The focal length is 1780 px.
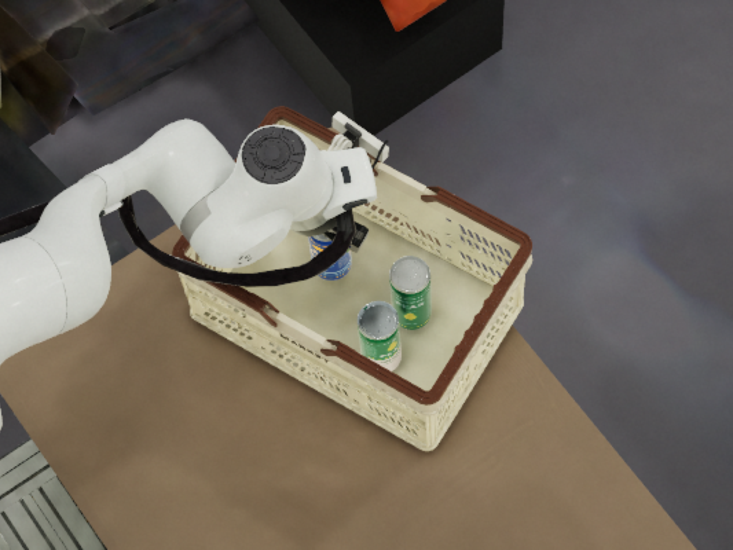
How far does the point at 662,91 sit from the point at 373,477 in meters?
1.472

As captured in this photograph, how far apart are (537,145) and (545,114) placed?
2.70 inches

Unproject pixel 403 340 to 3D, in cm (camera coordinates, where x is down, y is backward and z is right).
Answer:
(8.7, -237.3, 4.9)

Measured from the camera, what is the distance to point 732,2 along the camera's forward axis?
358.4cm

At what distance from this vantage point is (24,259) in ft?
5.933

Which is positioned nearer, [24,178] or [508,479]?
[508,479]

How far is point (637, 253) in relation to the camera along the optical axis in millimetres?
3379

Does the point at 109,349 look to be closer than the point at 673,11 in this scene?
Yes

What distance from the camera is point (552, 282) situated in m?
3.364

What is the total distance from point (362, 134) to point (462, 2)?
122.9 cm

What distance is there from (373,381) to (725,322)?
4.333 feet

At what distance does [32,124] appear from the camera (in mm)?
3549

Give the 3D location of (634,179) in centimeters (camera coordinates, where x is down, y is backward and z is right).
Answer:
(-18.4, -344.0, 51.7)

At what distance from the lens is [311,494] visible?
230.3 centimetres

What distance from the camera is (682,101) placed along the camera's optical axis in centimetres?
350.2

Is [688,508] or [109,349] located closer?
[109,349]

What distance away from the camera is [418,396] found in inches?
83.87
